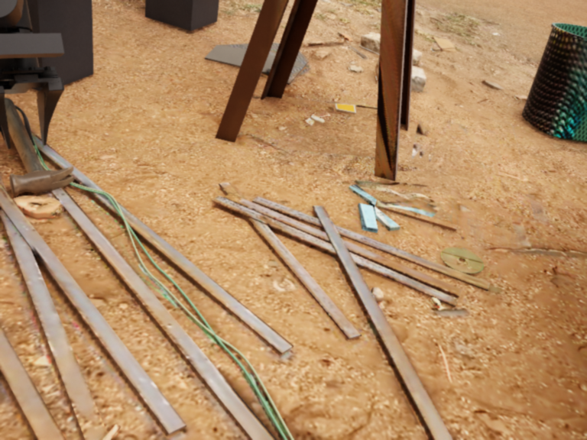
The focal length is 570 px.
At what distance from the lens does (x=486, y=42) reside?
74.54 inches

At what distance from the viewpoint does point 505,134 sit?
128.6 cm

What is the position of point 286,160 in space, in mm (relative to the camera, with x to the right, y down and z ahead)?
(-13, -108, 1024)

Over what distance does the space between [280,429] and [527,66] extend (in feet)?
5.286

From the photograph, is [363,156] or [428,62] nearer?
[363,156]

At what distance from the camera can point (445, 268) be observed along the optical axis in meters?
0.813

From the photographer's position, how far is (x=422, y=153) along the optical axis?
3.735 ft

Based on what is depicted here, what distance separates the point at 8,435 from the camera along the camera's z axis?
484 millimetres

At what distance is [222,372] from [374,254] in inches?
12.37

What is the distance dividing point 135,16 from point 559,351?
1.311m

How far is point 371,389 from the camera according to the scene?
59.7 centimetres

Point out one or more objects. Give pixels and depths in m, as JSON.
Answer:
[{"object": "green cutting disc", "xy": [454, 255], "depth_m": 0.849}, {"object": "metal stool", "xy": [400, 89], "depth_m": 0.944}, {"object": "long metal strip", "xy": [233, 399], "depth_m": 0.548}]

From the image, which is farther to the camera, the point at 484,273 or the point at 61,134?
the point at 61,134

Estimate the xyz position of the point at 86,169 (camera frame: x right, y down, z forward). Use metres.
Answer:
(-0.322, -0.079, 0.890)

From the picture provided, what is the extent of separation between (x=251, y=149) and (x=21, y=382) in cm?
61.2

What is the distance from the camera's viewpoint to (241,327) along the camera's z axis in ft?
2.113

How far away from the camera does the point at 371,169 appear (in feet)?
3.433
